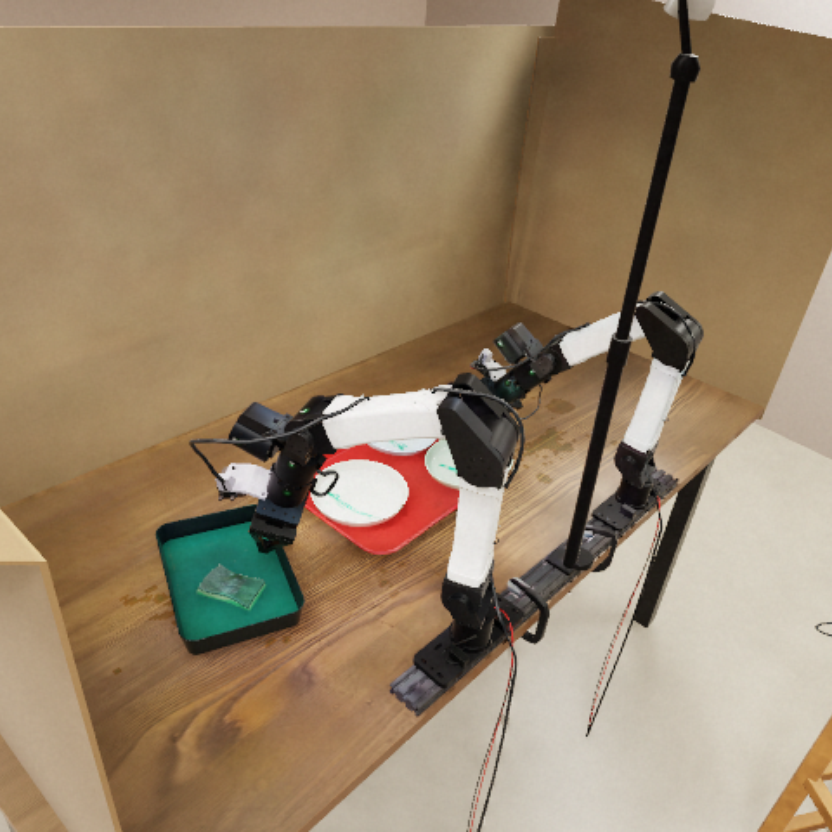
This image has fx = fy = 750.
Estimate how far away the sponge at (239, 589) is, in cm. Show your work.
Physical size ~ 9.3 cm
Endpoints: (204, 577), (259, 596)
Size in pixels = sqrt((259 - 204)**2 + (596 - 577)**2) = 58 px
Depth = focal length * physical size / size in pixels = 750 * 9.3 / 58 = 120.3 cm
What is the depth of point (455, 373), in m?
1.895
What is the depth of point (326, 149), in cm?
151.4
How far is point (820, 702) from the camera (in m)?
2.131
